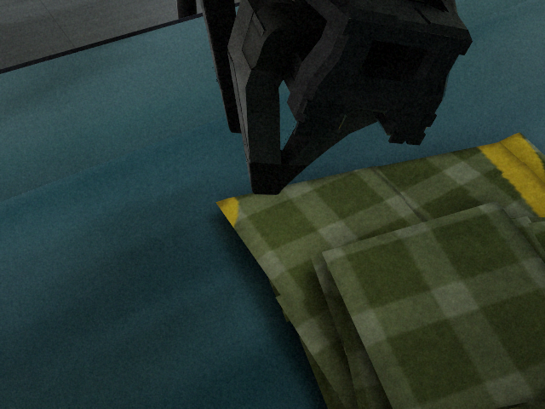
Q: Is the spot at pixel (12, 51) nearer to the camera than the spot at pixel (424, 164), or the other way round?
A: spot at pixel (424, 164)
Q: Need depth of the spot at pixel (295, 16) from the camera. [cm] Leave out the unit.
A: 16.4
Q: Estimate how far from the lens the spot at pixel (31, 290) is. [cm] Leave out the unit.
A: 25.7
Q: Depth estimate for the spot at pixel (414, 221), please. [cm] Leave out the unit.
A: 27.1
Q: Where along the depth axis is the spot at pixel (52, 42), counting from the camera in cm? Leave out the unit.
A: 179.8
Q: Find the depth of the spot at pixel (459, 205). [cm] Leave out the unit.
A: 27.3
